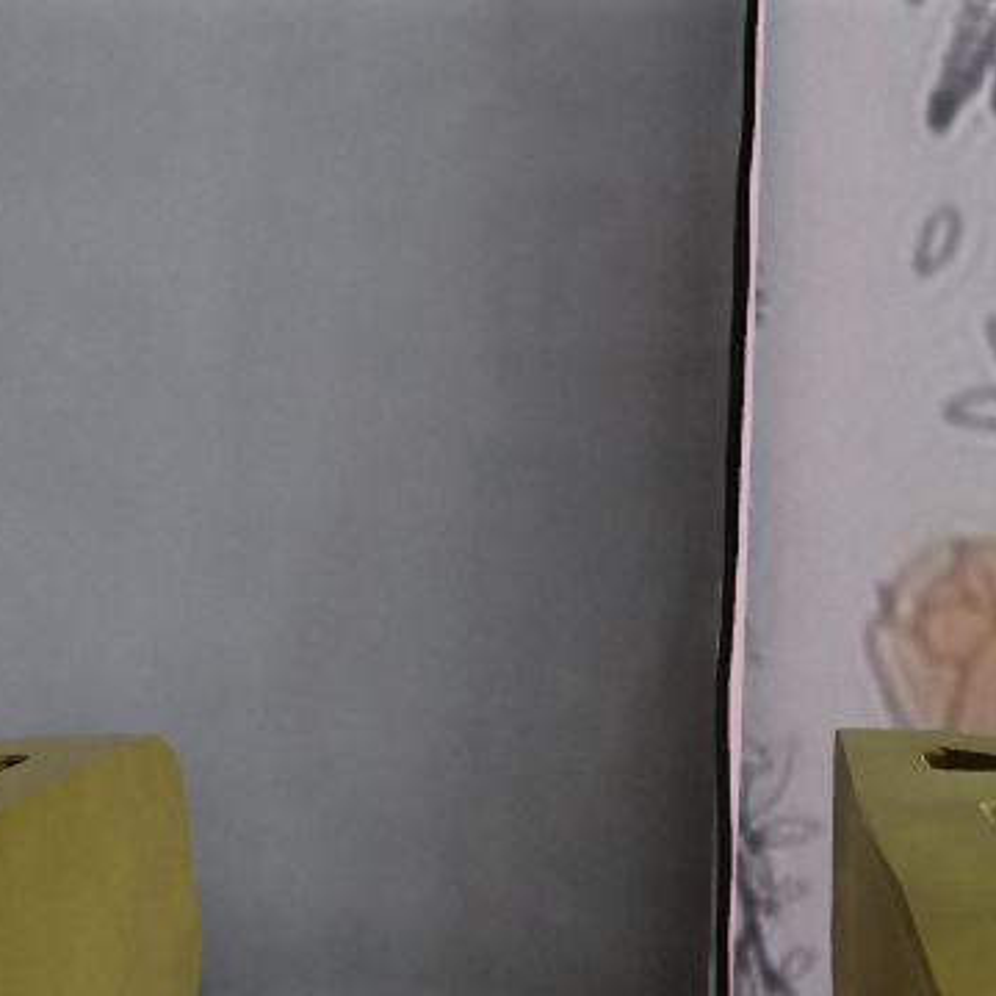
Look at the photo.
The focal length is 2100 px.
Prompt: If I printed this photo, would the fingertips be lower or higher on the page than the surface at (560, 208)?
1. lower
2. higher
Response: 1

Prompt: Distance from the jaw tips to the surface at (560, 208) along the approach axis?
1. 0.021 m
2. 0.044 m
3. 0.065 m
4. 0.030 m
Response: 3

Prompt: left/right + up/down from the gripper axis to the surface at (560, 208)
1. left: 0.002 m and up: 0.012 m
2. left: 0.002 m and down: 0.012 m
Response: 1

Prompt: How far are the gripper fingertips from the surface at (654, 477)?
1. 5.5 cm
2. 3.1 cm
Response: 1

